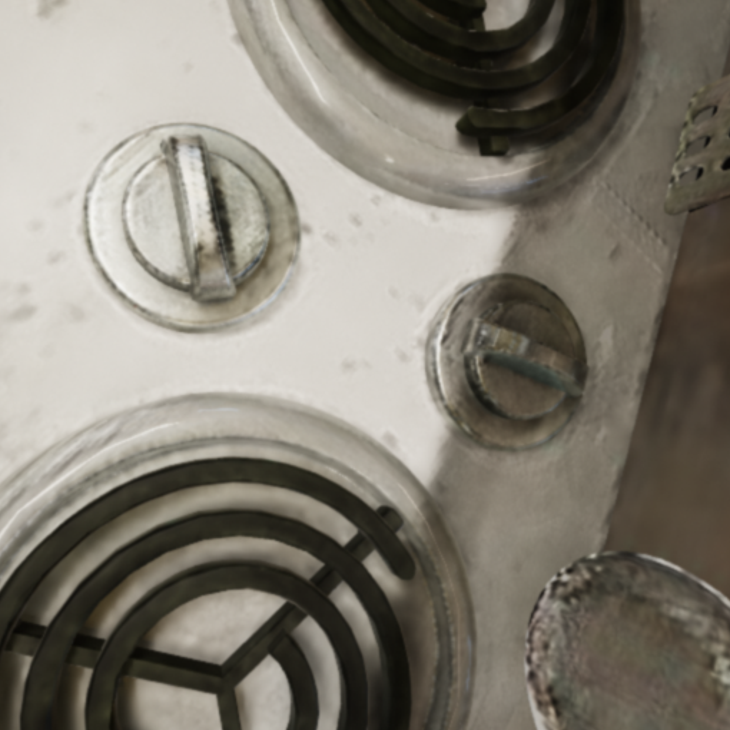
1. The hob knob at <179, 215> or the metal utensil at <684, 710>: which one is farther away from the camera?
the hob knob
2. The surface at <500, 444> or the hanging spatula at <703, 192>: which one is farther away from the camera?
the surface at <500, 444>
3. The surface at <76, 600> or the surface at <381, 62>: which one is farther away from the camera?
the surface at <381, 62>
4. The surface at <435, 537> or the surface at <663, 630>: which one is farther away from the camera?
the surface at <435, 537>
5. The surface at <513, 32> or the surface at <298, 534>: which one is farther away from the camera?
the surface at <513, 32>
